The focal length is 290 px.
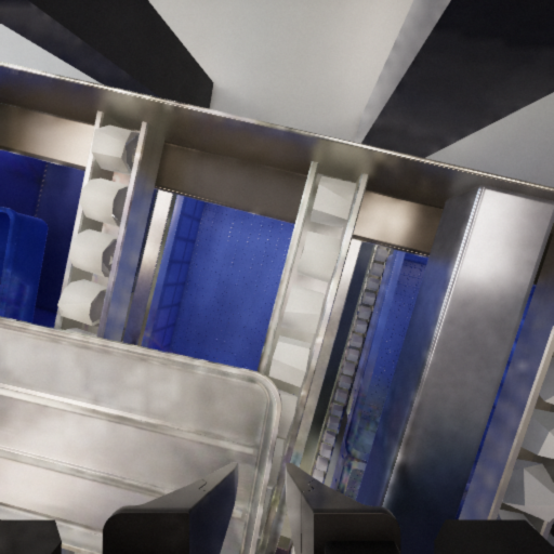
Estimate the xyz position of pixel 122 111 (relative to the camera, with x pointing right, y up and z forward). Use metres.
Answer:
(-0.102, 0.109, 0.195)

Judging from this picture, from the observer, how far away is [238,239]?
2.477 feet

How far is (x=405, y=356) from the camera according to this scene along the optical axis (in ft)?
0.640

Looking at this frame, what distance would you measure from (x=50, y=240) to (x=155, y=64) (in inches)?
20.99

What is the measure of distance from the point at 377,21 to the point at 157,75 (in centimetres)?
62.9

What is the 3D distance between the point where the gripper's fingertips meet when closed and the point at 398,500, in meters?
0.083

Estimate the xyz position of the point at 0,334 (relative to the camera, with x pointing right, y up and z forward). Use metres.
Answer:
(-0.196, -0.041, 0.208)

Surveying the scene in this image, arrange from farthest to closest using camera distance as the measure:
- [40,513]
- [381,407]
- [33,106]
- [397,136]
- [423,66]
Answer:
[381,407] → [397,136] → [423,66] → [33,106] → [40,513]

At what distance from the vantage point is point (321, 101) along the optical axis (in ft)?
2.875

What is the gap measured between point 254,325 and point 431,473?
609 mm

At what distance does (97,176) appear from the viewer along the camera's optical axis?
0.216m

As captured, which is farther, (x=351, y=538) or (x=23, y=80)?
(x=23, y=80)

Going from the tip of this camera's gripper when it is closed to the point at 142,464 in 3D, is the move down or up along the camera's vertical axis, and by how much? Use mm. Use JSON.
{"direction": "down", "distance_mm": 21}

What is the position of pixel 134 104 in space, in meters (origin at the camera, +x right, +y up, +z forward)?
(-0.085, 0.104, 0.176)

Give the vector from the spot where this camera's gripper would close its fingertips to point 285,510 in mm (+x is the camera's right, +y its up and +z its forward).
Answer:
(29, -487, 584)

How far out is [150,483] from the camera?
20.4 centimetres

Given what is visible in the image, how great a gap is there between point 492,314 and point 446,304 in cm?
2.5

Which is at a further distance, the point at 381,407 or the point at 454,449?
the point at 381,407

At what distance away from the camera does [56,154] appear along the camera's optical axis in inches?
9.84

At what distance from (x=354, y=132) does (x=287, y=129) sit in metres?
0.837

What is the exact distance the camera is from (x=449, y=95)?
344 mm

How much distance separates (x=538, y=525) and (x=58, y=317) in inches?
14.28

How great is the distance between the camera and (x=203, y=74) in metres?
0.831

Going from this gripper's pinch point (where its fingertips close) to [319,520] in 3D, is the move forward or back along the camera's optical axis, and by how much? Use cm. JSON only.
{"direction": "back", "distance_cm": 6.9}

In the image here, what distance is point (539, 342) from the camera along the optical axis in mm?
193

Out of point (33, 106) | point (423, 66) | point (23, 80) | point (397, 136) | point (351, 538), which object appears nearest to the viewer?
point (351, 538)

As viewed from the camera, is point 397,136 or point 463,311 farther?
point 397,136
